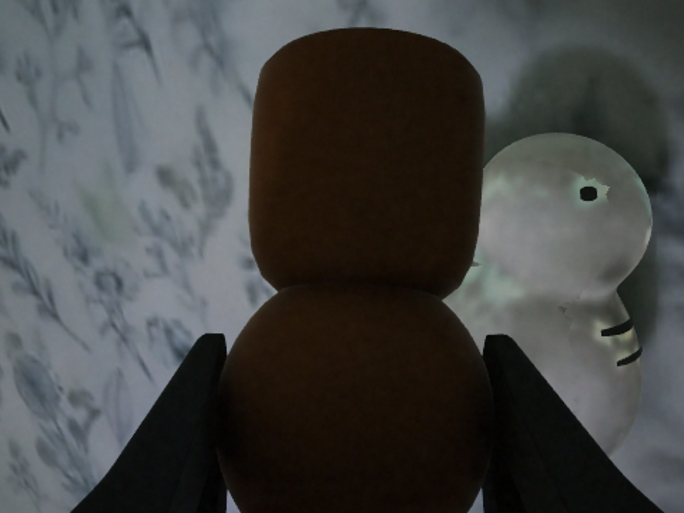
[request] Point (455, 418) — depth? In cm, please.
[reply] 10.1 centimeters.
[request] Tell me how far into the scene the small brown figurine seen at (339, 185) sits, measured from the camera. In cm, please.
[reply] 10.5 centimeters.
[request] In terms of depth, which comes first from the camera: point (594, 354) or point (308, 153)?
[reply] Point (308, 153).
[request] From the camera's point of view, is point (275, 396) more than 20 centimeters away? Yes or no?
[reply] No.
